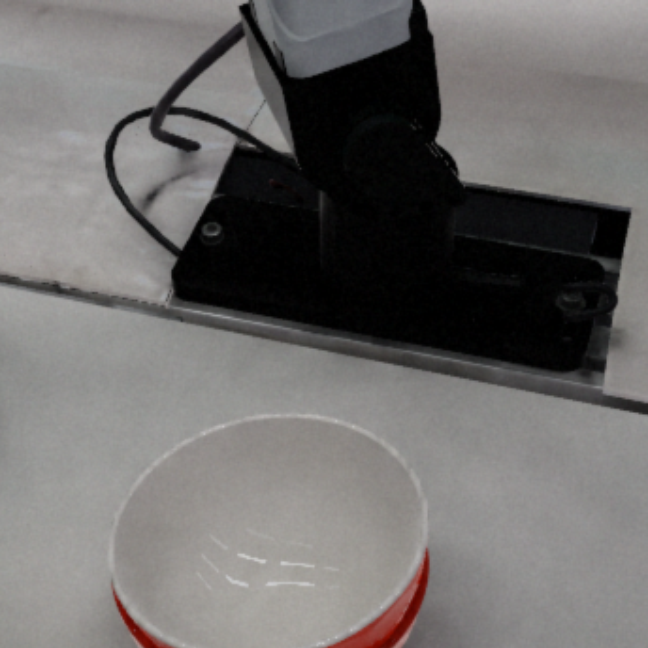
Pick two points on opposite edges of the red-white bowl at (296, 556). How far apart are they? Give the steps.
Actual size: about 11.2 cm
Edge pixels: (107, 549), (425, 549)
Apparent size = 425 - 107 = 318 px
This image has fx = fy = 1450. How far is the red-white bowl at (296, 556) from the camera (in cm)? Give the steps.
Distance from the camera = focal length * actual size / apparent size = 1450 * 11.2 / 318 = 51.1 cm
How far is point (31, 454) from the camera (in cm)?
64.1
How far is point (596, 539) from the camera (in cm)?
58.9
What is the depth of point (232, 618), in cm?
54.1
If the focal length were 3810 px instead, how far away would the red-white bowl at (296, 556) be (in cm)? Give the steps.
Distance from the camera = focal length * actual size / apparent size = 3810 * 11.2 / 318 = 134.2 cm
